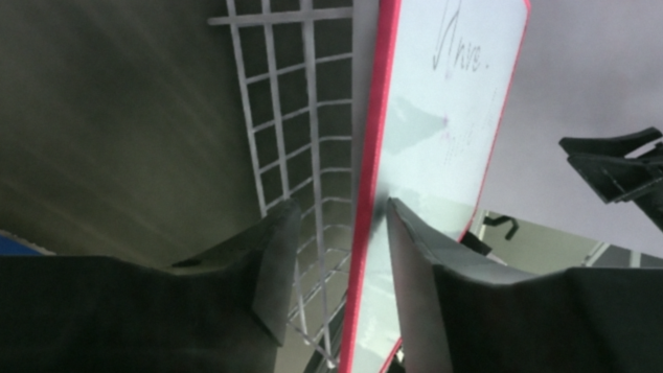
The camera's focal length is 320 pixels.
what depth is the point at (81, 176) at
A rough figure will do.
15 cm

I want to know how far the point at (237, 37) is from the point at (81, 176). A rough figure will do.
10 cm

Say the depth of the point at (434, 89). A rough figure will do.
17 cm

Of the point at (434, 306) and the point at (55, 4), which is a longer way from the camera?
the point at (55, 4)

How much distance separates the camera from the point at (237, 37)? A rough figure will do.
17 cm

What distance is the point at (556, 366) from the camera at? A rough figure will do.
4 cm

